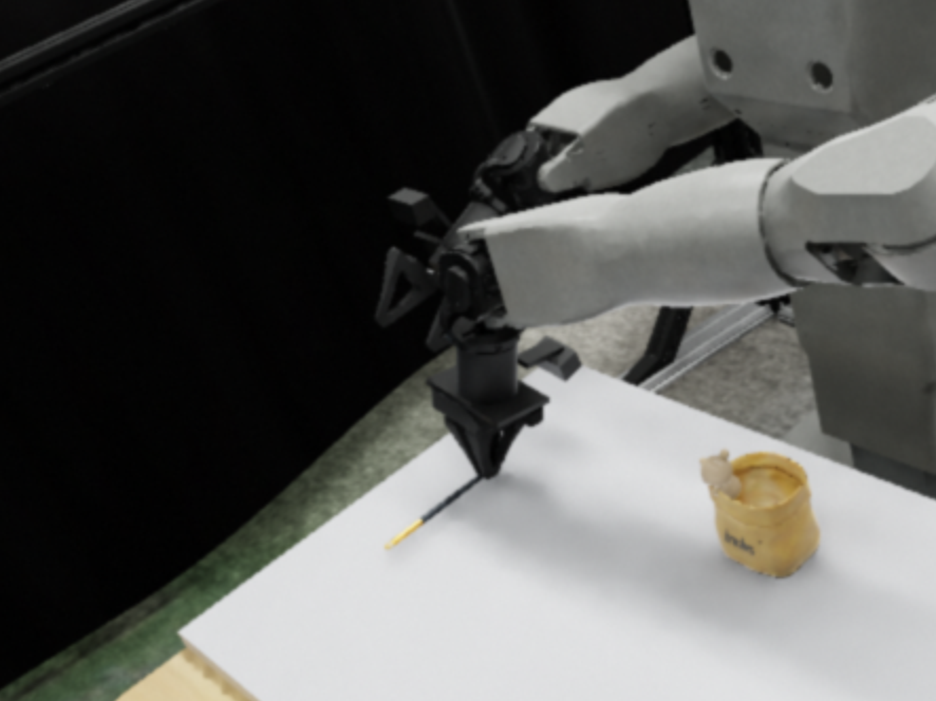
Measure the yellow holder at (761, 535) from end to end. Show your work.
True size ≈ 10.8 cm
Edge pixels: (748, 454), (781, 578)
Apparent size = √((781 − 748)² + (578 − 454)²) = 128 px
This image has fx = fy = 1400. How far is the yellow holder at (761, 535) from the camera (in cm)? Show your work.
Distance = focal length × true size / apparent size = 1400 × 10.8 / 128 = 118.1 cm
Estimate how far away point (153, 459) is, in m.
2.180
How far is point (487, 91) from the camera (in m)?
2.714
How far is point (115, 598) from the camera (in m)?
2.200
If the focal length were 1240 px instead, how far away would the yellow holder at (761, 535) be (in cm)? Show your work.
Distance = focal length × true size / apparent size = 1240 × 10.8 / 128 = 104.6 cm
